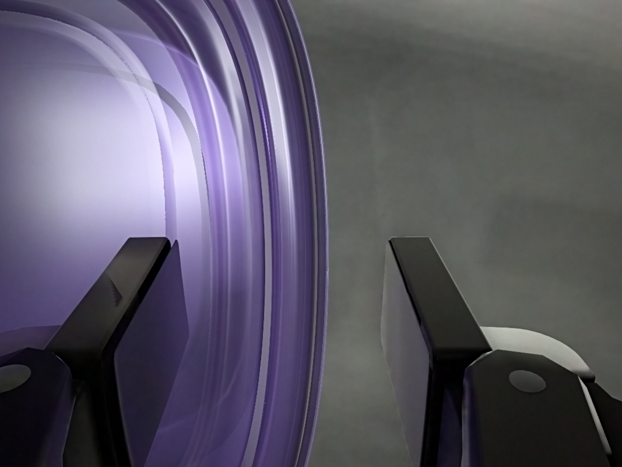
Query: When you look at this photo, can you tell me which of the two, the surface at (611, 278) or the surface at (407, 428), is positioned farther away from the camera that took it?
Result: The surface at (611, 278) is deeper.
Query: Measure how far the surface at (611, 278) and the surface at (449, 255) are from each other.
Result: Estimated: 4.9 cm.
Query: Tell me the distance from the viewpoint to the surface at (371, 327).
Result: Close to 16.7 cm.
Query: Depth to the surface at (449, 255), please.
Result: 16.4 cm from the camera.
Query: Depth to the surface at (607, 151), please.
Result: It's roughly 16.0 cm from the lens.
